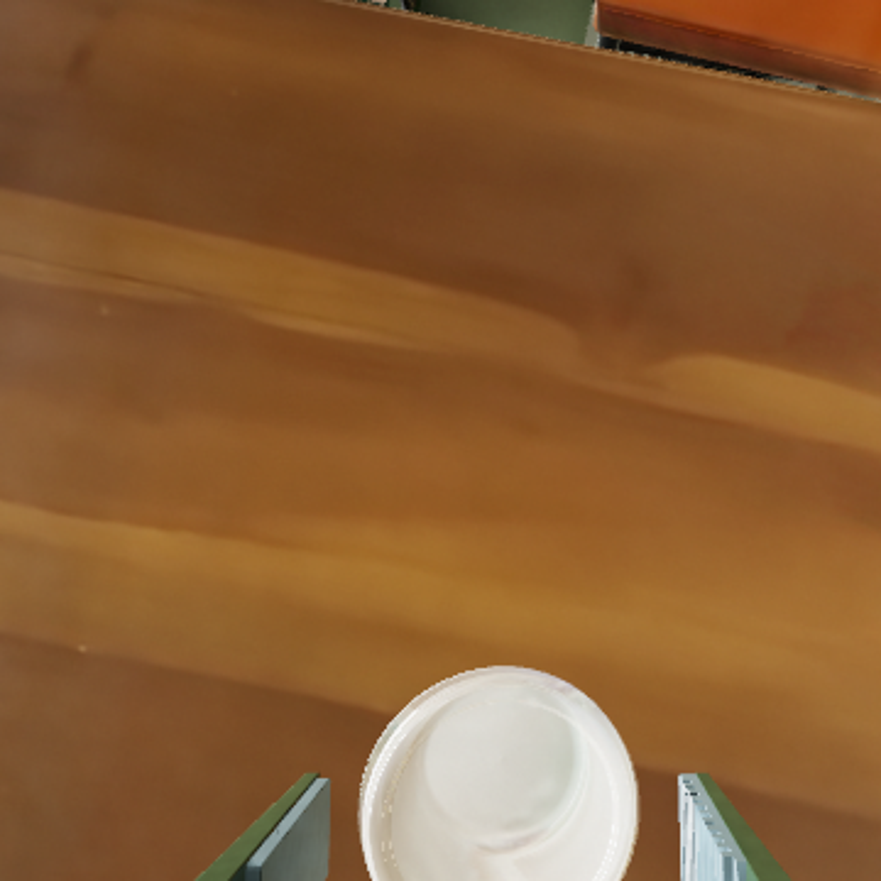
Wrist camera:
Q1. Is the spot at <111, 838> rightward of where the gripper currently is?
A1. No

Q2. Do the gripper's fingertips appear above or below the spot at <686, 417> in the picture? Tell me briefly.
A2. The gripper's fingertips appear below the spot at <686, 417> in the picture.

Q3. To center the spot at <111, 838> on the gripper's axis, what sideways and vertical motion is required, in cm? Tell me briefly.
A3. Move the gripper 12.6 centimeters left and 2.6 centimeters down.

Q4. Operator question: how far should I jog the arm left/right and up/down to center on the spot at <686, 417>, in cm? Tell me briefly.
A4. The offset is 5.6 centimeters right and 10.6 centimeters up.

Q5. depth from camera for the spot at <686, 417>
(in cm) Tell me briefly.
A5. I'd say 24.8 centimeters.

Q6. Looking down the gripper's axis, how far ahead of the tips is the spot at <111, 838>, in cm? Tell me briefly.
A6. 5.6 centimeters more.

